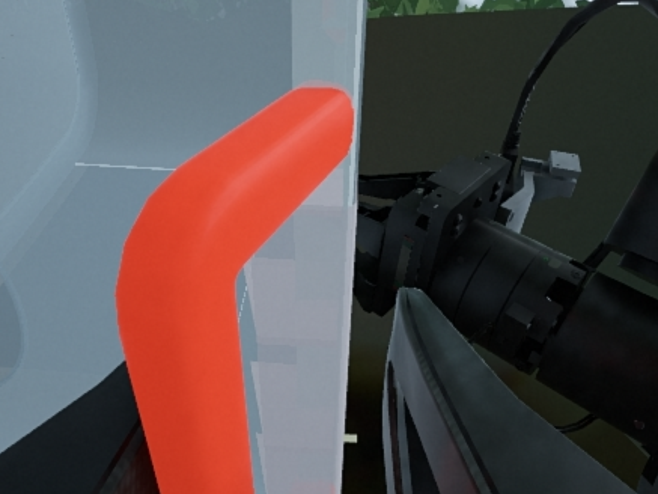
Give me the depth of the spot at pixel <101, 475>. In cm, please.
approx. 5.1 cm
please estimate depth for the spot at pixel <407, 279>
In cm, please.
approx. 27.6 cm
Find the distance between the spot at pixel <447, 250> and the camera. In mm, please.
approx. 272 mm
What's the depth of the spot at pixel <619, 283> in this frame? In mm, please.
approx. 258 mm
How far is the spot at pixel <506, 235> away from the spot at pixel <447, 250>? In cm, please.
approx. 2.9 cm
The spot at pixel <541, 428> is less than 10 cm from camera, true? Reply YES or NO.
YES
